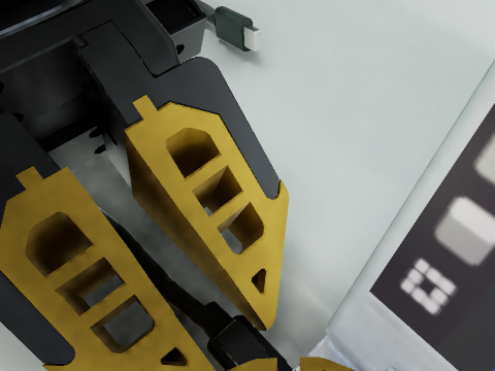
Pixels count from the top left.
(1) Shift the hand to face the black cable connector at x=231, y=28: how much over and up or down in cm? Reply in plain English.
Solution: Jog 2.5 cm to the left and 5.7 cm up.
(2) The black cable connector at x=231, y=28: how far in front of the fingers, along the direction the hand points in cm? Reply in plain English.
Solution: It's 14.4 cm.
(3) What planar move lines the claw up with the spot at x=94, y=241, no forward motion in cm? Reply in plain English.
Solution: 4.0 cm to the left and 2.3 cm up to line up with the spot at x=94, y=241.
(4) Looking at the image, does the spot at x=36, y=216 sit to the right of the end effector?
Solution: no
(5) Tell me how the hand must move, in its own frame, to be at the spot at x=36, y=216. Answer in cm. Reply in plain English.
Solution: The fingertips will meet the spot at x=36, y=216 after a gripper-frame move of 4.9 cm to the left, 3.0 cm up and 1.2 cm forward.
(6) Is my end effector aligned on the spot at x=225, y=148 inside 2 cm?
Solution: no
